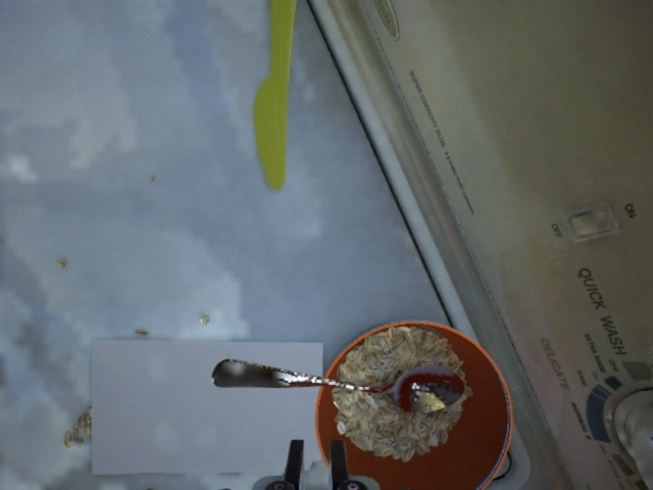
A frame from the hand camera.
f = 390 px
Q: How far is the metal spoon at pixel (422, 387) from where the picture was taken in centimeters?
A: 27
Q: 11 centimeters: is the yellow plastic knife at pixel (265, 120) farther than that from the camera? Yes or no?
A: yes
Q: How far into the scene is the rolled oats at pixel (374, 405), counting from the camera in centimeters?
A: 26
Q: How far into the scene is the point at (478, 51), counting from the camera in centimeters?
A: 20
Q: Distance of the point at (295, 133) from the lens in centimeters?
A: 28
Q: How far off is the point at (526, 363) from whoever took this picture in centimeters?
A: 25
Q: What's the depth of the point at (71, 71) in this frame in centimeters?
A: 28
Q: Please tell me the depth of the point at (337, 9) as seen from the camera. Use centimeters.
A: 28
